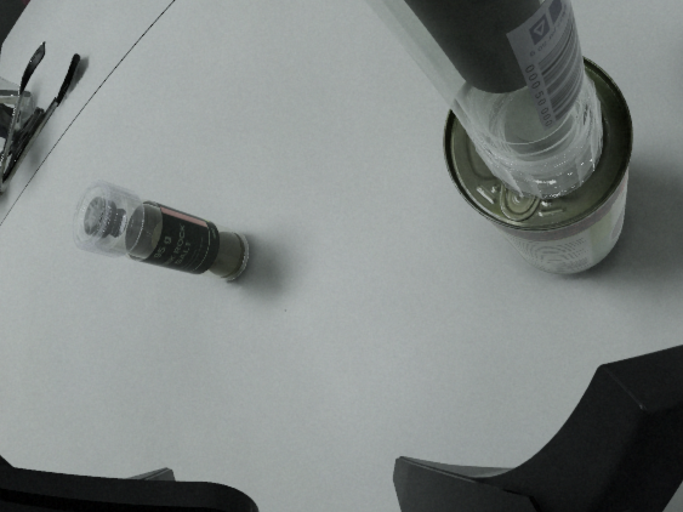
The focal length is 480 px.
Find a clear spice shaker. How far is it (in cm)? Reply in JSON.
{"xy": [115, 234], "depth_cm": 28.7}
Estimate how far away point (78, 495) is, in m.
0.04
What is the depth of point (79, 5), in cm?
81.9
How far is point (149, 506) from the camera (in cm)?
3.6
